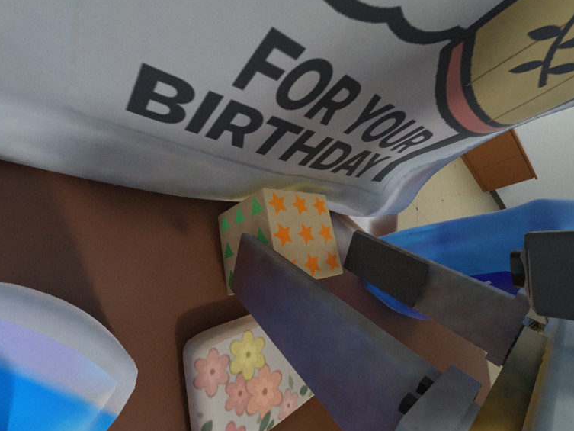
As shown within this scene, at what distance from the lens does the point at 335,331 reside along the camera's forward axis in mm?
76

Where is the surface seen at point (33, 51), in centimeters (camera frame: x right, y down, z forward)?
(-6.9, -4.5, 7.0)

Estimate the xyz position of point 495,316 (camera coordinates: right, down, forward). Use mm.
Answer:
(100, 48, 126)

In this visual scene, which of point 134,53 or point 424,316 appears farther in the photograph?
point 424,316

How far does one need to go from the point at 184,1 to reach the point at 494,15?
0.102m

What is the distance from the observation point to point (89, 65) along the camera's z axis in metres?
0.076

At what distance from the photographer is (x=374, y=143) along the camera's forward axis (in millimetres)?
156

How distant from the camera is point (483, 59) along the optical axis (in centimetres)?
11.0

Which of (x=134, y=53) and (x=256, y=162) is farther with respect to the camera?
(x=256, y=162)

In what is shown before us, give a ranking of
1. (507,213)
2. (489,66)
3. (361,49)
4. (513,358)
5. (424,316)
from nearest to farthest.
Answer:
(513,358) → (361,49) → (489,66) → (507,213) → (424,316)

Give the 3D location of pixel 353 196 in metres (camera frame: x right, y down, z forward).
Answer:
(0.057, -0.017, 0.225)

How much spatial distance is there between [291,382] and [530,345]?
12.5 cm

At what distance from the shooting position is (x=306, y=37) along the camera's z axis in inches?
3.19

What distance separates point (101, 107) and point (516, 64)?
0.171m

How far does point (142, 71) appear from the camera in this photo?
0.263ft

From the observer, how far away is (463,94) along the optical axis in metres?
0.129

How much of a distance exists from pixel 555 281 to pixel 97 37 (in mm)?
140

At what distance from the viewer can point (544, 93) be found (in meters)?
0.135

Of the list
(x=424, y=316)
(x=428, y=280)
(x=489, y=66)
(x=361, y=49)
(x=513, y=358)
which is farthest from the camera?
(x=424, y=316)

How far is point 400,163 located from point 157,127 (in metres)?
0.176

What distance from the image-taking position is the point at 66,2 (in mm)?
60

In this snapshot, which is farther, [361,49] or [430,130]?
[430,130]

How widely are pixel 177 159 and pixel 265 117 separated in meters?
0.049
